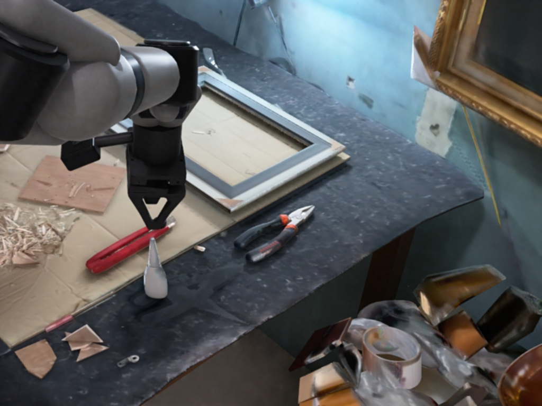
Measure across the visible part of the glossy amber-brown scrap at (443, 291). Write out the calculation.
Real span ≈ 12.8 cm
Edges: (421, 307), (485, 264)
Span in the image = √((485 - 421)² + (307 - 264)²) = 77 px
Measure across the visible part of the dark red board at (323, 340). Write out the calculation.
Real span ≈ 11.2 cm
Edges: (290, 365), (351, 319)
Span in the image = √((351 - 290)² + (365 - 319)²) = 76 px
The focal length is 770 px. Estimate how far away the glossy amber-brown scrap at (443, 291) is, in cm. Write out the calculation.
Depth = focal length × real span / span in the image = 770 × 12.8 / 77 = 128.0 cm
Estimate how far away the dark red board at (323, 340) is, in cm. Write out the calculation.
Depth = focal length × real span / span in the image = 770 × 11.2 / 76 = 113.5 cm
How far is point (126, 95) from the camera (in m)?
0.58
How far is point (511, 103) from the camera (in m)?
1.26
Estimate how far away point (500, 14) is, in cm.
121.7
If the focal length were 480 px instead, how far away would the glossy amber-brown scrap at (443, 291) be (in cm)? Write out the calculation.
Depth = focal length × real span / span in the image = 480 × 12.8 / 77 = 79.8 cm
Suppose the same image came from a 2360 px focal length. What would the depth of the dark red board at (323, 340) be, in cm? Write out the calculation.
Depth = focal length × real span / span in the image = 2360 × 11.2 / 76 = 347.8 cm
